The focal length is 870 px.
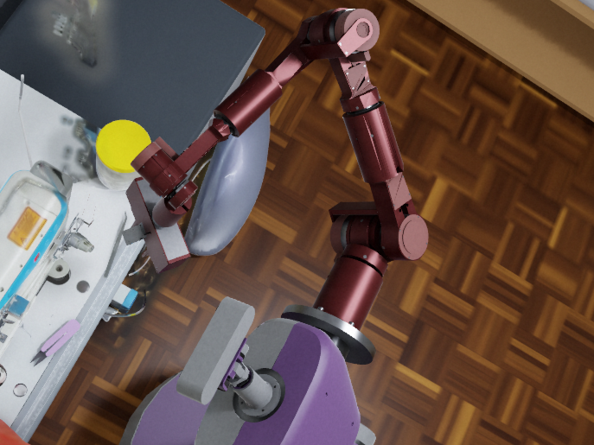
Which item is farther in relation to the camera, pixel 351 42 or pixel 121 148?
pixel 121 148

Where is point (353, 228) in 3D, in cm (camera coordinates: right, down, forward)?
(10.1, 1.1, 157.2)

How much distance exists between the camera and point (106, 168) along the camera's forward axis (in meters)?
1.733

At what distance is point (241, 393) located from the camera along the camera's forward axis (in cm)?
132.1

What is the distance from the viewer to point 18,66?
1.946 meters

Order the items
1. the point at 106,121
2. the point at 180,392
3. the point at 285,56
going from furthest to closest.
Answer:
the point at 106,121
the point at 285,56
the point at 180,392

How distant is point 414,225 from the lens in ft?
5.002

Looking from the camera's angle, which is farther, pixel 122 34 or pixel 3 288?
pixel 122 34

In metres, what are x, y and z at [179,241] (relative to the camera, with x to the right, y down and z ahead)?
(-0.204, 0.033, 1.517)

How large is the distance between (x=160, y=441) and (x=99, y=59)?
36.82 inches

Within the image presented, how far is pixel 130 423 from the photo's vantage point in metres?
2.316

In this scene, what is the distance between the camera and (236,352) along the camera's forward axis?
1.256m

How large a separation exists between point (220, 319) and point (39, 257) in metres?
0.417

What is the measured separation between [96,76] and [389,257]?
86.2 centimetres

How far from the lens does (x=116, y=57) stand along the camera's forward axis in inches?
79.67

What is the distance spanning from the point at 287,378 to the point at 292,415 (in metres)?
0.064

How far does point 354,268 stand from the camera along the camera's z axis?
1.515m
